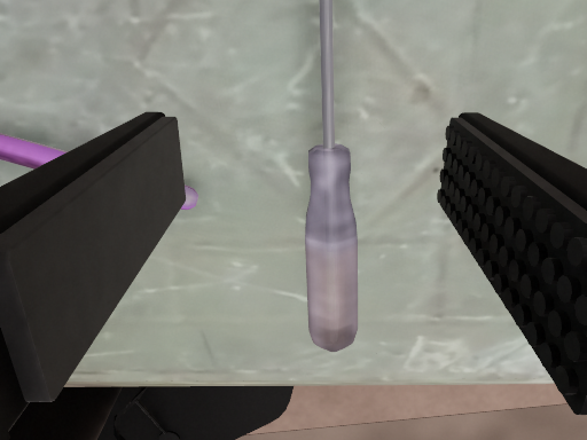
What's the camera's distance to pixel (511, 264)? A rough figure will do. Tell me briefly. Somewhere near 7 centimeters.
What's the camera's distance to the translucent purplish handled screwdriver seen at (330, 206)? A rough figure will do. Tell me briefly. Somewhere near 15 centimeters.
What's the camera's distance to pixel (449, 128)? A rough figure will do. Tell me briefly. Somewhere near 10 centimeters.
What's the camera's distance to pixel (250, 411)? A rough figure will do. Tell me briefly. Somewhere near 60 centimeters.
What's the camera's distance to pixel (137, 178)? A rough figure will do. Tell me briefly. Somewhere near 8 centimeters.
What's the camera's distance to pixel (464, 222)? A rough figure will do. Tell me briefly. Somewhere near 9 centimeters.
How far off is pixel (112, 393) from whoever took this picture? A rough figure will do. Tell me briefly. Depth: 47 centimeters.
